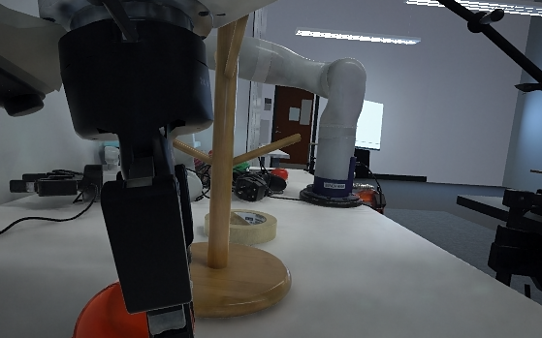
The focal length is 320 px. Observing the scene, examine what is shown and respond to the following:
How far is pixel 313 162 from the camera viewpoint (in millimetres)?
1476

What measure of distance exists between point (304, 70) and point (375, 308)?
23.80 inches

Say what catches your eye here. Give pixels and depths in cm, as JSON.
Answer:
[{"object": "wooden mug tree", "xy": [218, 278], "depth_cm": 31.7}]

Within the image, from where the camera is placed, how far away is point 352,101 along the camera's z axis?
757 millimetres

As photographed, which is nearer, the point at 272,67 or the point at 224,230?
the point at 224,230

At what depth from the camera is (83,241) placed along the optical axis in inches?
16.64

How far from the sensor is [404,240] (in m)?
0.540

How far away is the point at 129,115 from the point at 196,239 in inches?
13.82

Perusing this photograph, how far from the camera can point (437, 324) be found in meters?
0.292

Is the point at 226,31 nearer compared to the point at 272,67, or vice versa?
the point at 226,31

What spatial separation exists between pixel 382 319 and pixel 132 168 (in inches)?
10.45

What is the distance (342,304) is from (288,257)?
123 millimetres

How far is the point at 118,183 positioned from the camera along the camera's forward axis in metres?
0.117

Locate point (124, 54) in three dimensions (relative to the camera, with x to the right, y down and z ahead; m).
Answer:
(-0.065, -0.051, 0.142)

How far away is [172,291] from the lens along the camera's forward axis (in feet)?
0.430

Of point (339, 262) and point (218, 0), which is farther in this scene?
point (339, 262)

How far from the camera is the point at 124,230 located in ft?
0.384

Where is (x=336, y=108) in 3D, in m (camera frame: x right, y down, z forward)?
(0.153, -0.139, 0.756)
